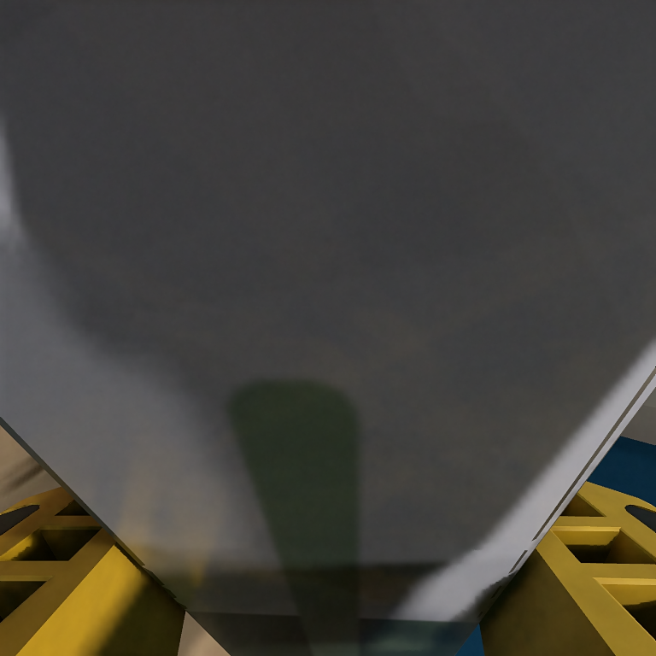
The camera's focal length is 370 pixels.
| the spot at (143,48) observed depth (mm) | 17 |
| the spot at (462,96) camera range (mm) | 18 |
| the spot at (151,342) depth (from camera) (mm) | 29 |
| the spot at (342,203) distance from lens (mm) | 21 |
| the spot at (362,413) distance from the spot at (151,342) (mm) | 19 |
